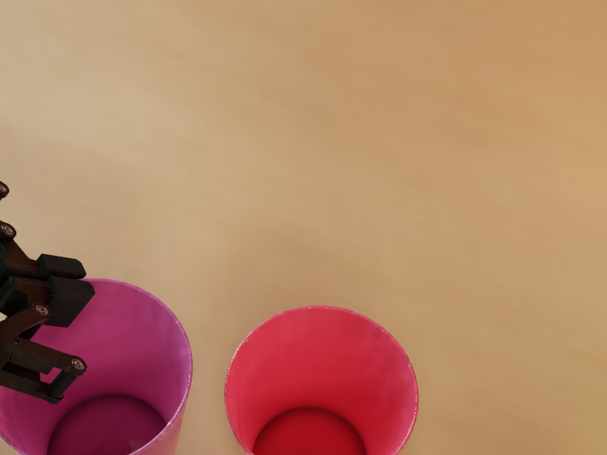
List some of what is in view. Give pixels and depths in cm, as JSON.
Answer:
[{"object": "pinkish-red plastic cup", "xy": [306, 419], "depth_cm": 54.8}]

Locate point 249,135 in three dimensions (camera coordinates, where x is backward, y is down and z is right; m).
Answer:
(-0.627, -0.047, -0.027)

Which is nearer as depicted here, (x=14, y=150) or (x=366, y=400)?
(x=366, y=400)

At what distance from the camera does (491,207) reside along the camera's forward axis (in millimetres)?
613

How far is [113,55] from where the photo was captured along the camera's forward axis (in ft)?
2.123

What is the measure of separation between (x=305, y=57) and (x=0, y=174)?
171 millimetres

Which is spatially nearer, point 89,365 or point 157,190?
point 89,365

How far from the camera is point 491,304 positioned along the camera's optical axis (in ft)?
1.922

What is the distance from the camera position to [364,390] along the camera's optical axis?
1.709 ft

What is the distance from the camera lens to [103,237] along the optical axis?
0.592 metres

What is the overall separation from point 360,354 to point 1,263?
0.501 ft

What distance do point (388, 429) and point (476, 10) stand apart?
0.273 metres

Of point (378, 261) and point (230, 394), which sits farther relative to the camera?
point (378, 261)

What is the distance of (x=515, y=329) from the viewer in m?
0.580

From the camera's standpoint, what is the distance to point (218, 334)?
1.869 ft

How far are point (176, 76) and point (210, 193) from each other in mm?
74

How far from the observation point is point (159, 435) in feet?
1.392

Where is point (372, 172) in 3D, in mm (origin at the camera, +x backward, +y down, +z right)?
(-620, -28, 35)
